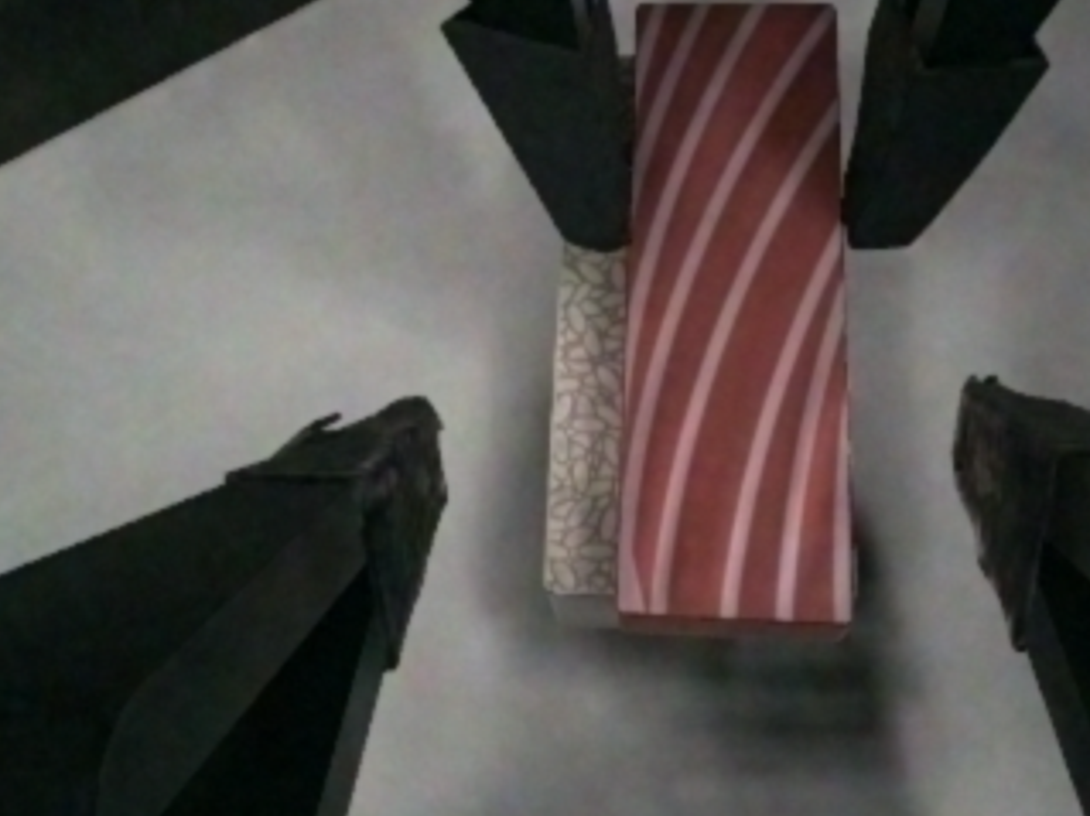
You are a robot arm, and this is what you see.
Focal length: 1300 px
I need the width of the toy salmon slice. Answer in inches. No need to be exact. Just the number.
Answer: 1
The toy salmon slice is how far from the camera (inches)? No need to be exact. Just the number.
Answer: 6
